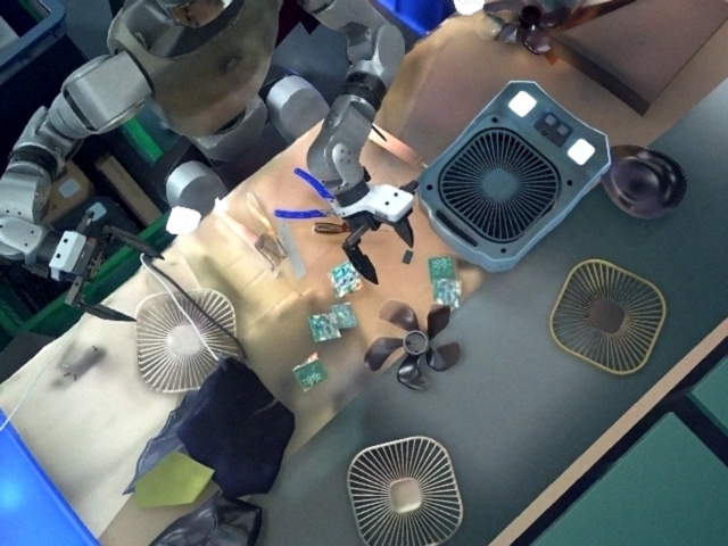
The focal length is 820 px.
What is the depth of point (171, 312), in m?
1.25
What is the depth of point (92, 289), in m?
1.65
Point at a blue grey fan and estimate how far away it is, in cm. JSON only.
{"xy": [538, 145], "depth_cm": 125.6}
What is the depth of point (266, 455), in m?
1.18
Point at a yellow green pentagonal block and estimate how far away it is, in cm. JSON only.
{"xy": [160, 480], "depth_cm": 117.7}
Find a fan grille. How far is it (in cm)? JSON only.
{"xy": [606, 311], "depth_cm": 122.8}
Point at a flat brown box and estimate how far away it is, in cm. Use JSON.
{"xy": [620, 44], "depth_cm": 130.2}
